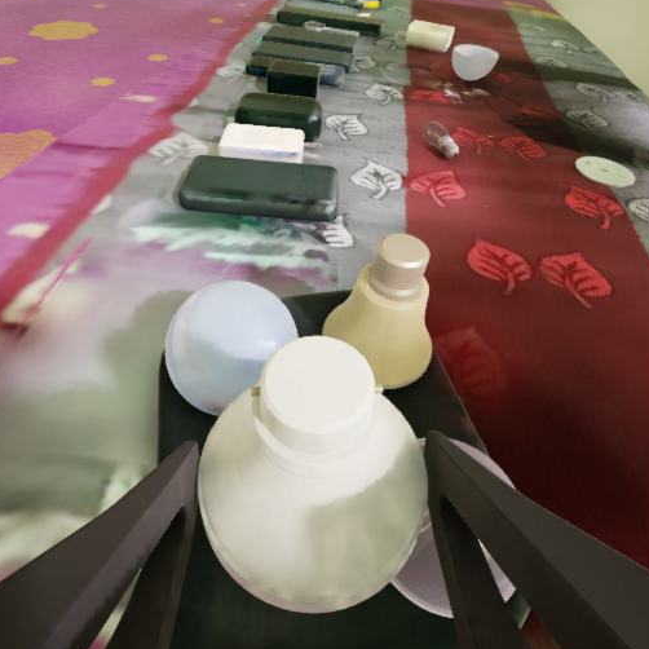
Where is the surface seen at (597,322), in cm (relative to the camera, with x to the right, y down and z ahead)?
(18.3, -0.3, 29.5)

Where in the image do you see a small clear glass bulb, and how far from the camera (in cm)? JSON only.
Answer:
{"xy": [444, 146], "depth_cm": 42.1}

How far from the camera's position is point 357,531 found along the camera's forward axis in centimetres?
9.2

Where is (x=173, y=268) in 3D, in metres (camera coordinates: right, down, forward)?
(-0.103, -0.039, 0.283)

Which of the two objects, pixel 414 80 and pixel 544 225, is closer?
pixel 544 225

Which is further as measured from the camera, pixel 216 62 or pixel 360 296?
pixel 216 62

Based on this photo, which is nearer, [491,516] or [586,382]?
[491,516]

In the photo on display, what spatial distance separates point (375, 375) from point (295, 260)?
12.5cm

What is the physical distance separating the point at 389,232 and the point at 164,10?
2.131 feet

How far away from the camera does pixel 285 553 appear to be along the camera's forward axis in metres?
0.092

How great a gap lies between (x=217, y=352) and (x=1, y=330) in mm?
162

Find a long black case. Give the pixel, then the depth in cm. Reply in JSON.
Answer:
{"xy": [300, 17], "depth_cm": 65.7}

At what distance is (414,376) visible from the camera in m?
0.205

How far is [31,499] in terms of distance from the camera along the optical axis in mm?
185

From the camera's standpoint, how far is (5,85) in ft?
1.454

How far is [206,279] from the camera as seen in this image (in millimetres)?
279

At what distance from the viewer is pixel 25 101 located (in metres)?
0.424

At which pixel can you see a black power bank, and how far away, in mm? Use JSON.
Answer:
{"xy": [312, 197], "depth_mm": 327}

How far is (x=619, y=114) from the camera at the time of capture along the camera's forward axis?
538 millimetres

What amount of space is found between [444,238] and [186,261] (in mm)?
200
